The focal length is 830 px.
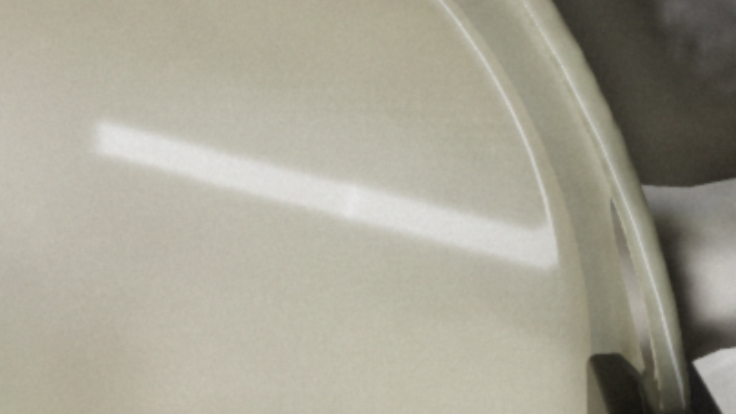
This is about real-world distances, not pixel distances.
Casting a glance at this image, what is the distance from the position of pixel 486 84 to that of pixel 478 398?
0.232 ft

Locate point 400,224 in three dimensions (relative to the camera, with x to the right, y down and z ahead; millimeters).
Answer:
(7, 4, 185)

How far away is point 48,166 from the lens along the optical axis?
0.219 metres

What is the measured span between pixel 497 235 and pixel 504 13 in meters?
0.046

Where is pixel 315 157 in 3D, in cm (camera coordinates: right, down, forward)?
(-1.2, -1.1, 19.0)

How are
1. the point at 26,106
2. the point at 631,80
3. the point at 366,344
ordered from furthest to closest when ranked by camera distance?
the point at 26,106
the point at 366,344
the point at 631,80

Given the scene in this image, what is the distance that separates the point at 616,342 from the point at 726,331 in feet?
0.160

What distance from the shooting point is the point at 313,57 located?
0.185 meters

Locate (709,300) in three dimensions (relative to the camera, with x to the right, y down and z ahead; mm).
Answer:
(50, 14, 118)

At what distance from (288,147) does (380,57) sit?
0.101 ft

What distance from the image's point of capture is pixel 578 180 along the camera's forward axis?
0.539 feet

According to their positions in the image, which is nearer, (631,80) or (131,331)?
(631,80)

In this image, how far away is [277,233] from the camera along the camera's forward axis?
7.78 inches

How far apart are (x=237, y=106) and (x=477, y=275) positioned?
6.7 centimetres

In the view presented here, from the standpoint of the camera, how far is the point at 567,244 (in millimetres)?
171

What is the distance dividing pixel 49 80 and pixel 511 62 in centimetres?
11.6

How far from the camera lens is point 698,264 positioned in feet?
0.387

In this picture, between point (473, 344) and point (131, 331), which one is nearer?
point (473, 344)

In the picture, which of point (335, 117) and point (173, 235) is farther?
point (173, 235)

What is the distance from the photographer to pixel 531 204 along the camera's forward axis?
6.80 inches

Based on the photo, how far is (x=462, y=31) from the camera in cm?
17.1

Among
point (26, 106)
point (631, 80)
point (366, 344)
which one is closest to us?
point (631, 80)

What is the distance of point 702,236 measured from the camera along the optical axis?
11.7 centimetres
